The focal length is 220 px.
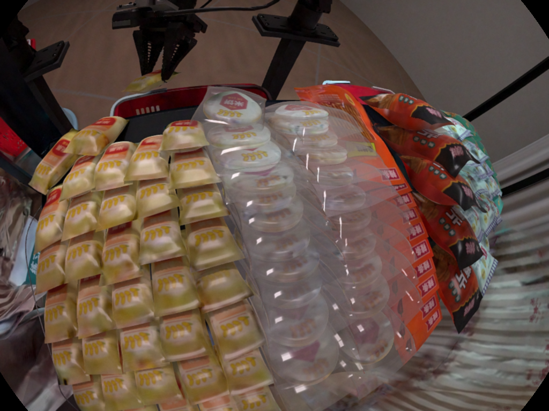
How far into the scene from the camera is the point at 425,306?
0.26 m

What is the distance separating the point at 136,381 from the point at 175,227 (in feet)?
0.47

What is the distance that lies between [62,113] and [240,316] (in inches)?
24.88

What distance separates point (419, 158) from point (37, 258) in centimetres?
105.3

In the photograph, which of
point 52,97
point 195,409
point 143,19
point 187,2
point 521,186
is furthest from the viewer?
point 521,186

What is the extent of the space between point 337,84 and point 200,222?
596mm

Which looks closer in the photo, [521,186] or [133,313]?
[133,313]

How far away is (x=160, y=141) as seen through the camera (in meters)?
0.20

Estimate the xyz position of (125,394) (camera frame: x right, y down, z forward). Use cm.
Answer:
(-12.3, 15.7, 10.4)

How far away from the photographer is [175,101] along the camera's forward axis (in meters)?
0.45

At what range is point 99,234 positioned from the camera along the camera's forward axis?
15.9cm

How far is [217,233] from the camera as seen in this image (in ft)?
0.58

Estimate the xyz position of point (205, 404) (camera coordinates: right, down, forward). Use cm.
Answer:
(-6.3, 18.2, 13.6)

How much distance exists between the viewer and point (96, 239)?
152 millimetres

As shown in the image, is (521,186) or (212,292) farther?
(521,186)

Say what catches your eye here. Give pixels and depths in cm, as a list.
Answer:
- orange chip bag (450,157): 25.5 cm

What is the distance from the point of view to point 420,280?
0.27 metres

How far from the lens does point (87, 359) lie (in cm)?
10.6
